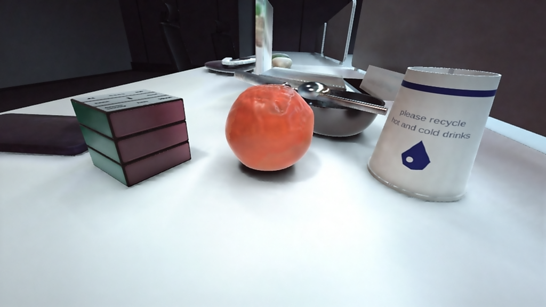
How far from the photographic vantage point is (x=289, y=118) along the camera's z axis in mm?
155

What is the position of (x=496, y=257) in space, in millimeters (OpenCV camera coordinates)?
(124, 58, 123)

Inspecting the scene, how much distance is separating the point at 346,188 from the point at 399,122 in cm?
6.5

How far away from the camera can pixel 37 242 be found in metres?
0.120

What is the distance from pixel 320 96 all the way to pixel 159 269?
216 mm

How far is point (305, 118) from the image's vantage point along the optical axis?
0.164 m

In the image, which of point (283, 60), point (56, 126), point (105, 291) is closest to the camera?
point (105, 291)

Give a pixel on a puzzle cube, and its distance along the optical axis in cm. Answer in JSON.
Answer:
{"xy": [144, 122], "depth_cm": 16.2}

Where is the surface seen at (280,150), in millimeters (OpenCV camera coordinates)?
(6, -2, 160)

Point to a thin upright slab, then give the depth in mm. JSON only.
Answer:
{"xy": [262, 37], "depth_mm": 476}

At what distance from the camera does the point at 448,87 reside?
142 millimetres

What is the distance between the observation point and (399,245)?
12.7cm

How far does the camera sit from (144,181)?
17.5 cm

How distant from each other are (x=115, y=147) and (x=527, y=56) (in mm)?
459

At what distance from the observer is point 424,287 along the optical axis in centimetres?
10.6

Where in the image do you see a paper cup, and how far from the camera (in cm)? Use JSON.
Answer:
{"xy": [448, 126], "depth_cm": 14.8}

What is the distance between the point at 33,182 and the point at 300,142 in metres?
0.204

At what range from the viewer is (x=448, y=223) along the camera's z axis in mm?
145

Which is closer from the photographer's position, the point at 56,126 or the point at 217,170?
the point at 217,170

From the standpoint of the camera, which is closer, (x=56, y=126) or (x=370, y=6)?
(x=56, y=126)

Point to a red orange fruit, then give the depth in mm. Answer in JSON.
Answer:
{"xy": [260, 141], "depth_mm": 157}
